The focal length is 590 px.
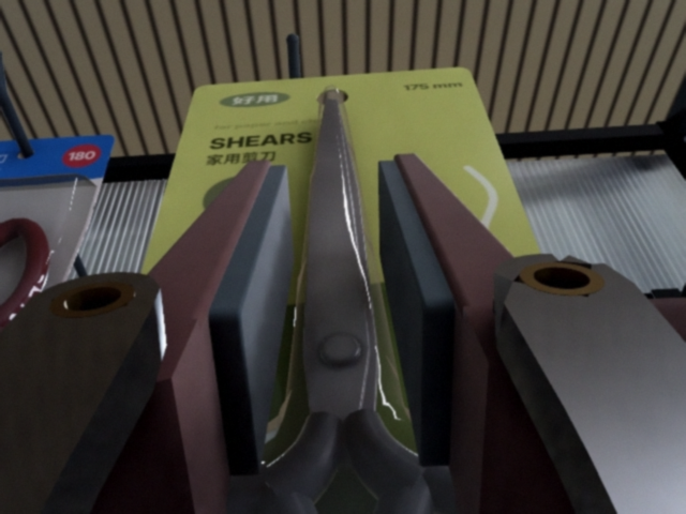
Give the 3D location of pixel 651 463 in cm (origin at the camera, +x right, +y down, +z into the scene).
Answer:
(1.4, 0.9, 2.6)

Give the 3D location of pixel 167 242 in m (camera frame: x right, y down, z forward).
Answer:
(-0.038, -0.003, 0.130)

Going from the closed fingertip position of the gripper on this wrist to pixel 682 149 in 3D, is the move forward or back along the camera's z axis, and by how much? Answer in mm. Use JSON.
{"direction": "forward", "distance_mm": 459}

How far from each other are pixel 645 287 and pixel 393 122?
0.41 m

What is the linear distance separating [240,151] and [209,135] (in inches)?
0.50

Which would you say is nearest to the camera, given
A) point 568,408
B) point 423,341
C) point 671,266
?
point 568,408

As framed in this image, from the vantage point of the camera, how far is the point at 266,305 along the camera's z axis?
2.84 inches

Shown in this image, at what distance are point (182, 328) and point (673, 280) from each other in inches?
20.94

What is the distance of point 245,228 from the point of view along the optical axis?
7.6 centimetres

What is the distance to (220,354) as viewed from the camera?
2.19 inches

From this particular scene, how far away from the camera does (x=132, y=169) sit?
586 millimetres

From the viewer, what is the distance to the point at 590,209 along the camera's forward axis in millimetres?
556

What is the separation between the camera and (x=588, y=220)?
0.55 metres

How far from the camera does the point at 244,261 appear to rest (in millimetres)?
65

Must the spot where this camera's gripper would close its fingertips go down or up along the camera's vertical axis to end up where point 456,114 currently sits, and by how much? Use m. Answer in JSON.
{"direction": "up", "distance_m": 0.031}

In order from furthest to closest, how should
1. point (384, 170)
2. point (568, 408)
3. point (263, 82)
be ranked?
point (263, 82) > point (384, 170) > point (568, 408)

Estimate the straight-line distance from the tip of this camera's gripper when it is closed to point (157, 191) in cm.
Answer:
51.5

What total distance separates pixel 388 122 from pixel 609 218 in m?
0.45

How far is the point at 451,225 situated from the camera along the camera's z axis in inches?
2.80

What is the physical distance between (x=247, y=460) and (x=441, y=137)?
11.1 cm

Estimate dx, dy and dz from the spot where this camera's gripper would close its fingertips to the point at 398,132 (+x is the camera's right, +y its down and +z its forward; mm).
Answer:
(16, -25, 45)

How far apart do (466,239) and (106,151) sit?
0.26 metres

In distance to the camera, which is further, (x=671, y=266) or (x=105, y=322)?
(x=671, y=266)

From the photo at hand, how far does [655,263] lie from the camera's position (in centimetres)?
50.7

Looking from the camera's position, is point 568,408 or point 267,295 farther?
point 267,295

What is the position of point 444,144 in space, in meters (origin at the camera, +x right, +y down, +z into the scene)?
(0.026, -0.029, 0.150)

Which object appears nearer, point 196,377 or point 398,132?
point 196,377
